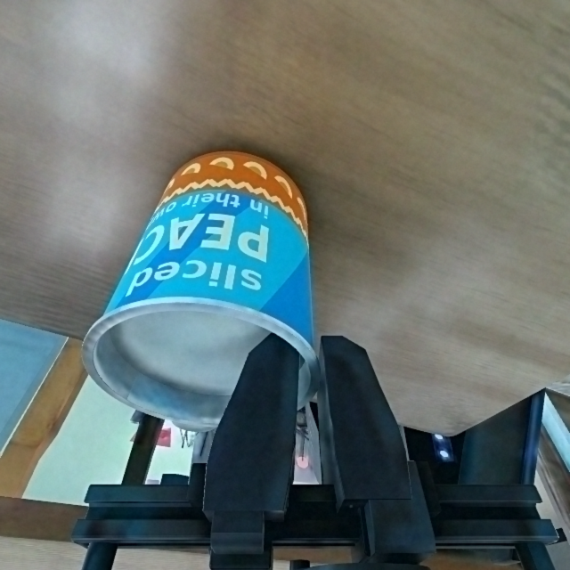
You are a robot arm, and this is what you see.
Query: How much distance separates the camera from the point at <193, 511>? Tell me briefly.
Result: Depth: 7.7 centimetres.
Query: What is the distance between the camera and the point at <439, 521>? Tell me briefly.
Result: Approximately 7.3 centimetres.
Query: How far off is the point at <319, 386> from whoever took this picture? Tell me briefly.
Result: Depth: 10.3 centimetres.
